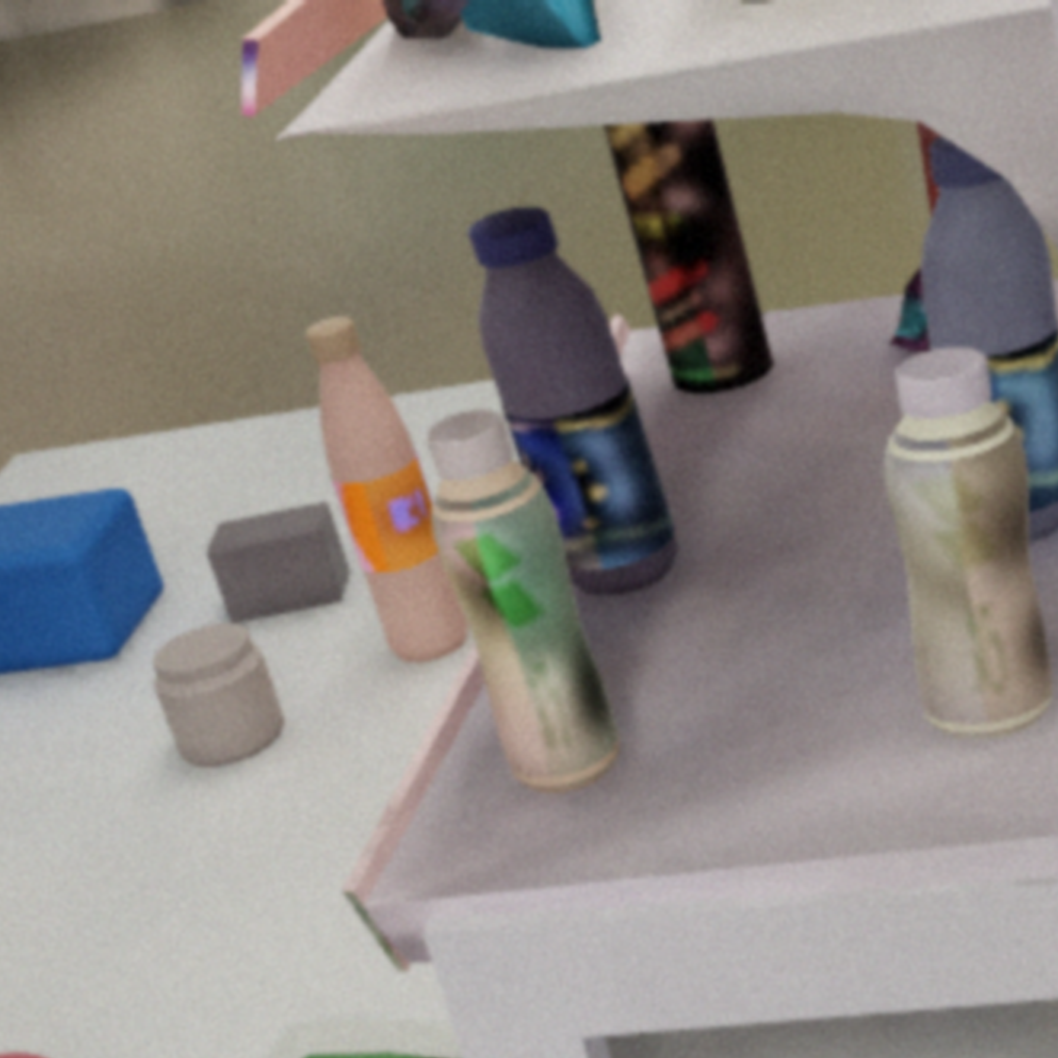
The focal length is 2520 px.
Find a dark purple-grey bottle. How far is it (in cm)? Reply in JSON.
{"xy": [612, 503], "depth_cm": 129.4}
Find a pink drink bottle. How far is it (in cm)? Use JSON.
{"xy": [410, 592], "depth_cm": 164.9}
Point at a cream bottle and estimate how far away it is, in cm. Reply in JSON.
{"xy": [931, 497], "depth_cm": 105.5}
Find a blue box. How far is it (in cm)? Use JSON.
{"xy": [59, 602], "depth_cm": 176.3}
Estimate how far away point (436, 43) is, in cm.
102.1
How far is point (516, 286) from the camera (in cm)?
124.9
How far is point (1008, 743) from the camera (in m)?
1.107
